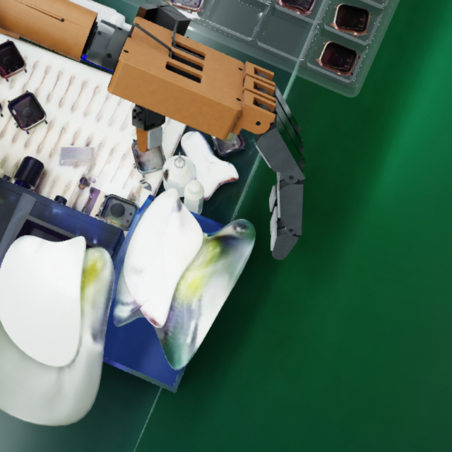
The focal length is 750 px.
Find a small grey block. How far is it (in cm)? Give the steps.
Position in the image: (88, 152)
Edge pixels: (60, 152), (96, 154)
Span in the image = √((96 − 60)² + (154 − 152)²) = 36 px
Physical span ≈ 4.5 cm
Distance = focal length × physical span / span in the image = 750 × 4.5 / 36 = 93.8 cm
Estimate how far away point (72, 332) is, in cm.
74.9
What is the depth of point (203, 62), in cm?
75.1
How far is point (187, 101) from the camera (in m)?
0.698
